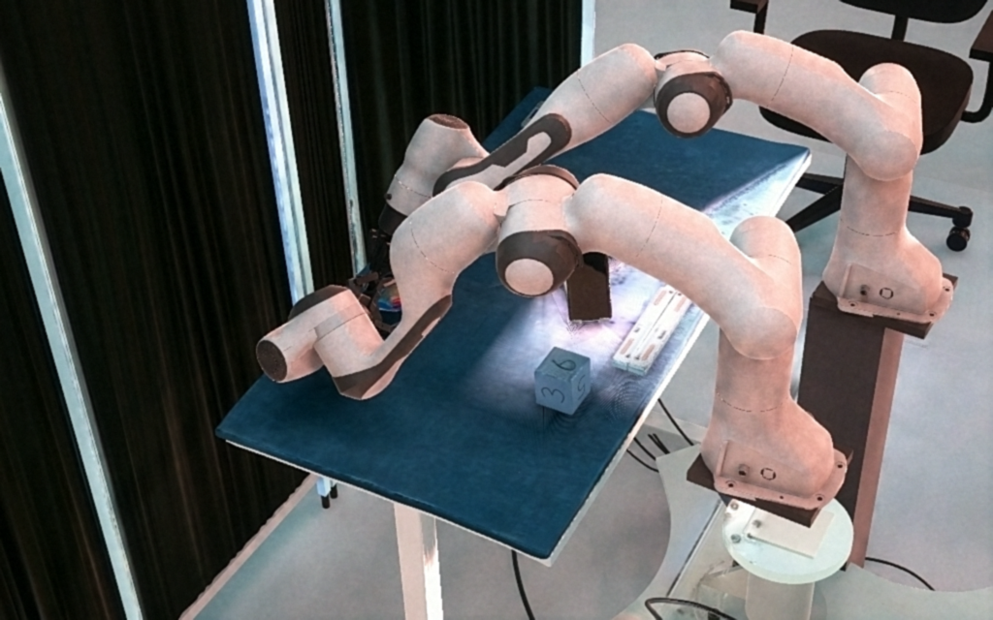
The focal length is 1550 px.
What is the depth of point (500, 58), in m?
3.454
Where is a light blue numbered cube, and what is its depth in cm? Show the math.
Pixel: (560, 380)
Edge pixels: (553, 408), (572, 351)
Size in pixels = √((572 − 553)² + (408 − 351)²) = 60 px
Real size ≈ 9.8 cm
Depth = focal length × real size ÷ size in pixels = 1550 × 9.8 ÷ 60 = 253.2 cm
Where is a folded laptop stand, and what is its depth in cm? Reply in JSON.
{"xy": [636, 359], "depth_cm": 258.7}
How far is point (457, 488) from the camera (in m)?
2.389
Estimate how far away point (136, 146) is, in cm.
248.5
